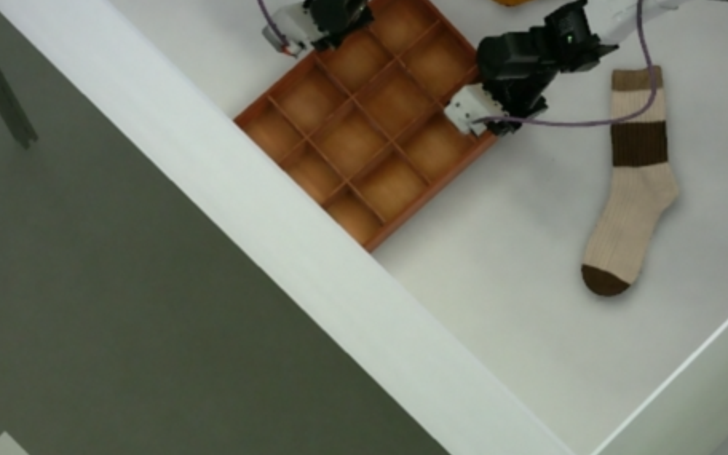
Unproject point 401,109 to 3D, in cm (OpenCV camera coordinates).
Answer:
(5.2, -16.4, 443.9)

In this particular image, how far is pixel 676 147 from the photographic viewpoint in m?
4.417

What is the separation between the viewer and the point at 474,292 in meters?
4.388

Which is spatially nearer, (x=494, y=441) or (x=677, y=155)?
(x=494, y=441)

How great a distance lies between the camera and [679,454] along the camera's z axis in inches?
159.64

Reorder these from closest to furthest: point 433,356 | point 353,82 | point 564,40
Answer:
point 433,356, point 564,40, point 353,82

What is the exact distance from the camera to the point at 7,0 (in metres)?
4.383

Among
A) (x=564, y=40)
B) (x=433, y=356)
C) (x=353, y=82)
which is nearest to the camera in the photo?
(x=433, y=356)

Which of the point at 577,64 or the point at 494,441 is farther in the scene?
the point at 577,64

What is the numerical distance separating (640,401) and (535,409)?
0.470 ft

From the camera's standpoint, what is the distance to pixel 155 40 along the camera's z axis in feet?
14.768

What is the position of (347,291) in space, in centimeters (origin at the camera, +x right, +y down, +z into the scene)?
(-2.0, 7.7, 385.5)

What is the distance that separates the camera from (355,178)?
4392 millimetres

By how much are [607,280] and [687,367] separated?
37.16 inches

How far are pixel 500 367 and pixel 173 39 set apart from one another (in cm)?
65.9

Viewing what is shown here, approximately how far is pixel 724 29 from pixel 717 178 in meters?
0.213

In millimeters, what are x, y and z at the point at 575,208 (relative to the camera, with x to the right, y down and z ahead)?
(291, -26, 4406)

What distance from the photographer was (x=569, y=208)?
4407 mm

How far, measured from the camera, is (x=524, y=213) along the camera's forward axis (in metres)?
4.409

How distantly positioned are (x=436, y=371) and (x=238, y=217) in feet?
1.727

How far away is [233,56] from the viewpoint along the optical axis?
176.71 inches

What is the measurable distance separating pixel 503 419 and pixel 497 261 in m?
0.806

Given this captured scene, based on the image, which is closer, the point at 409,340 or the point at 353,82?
the point at 409,340
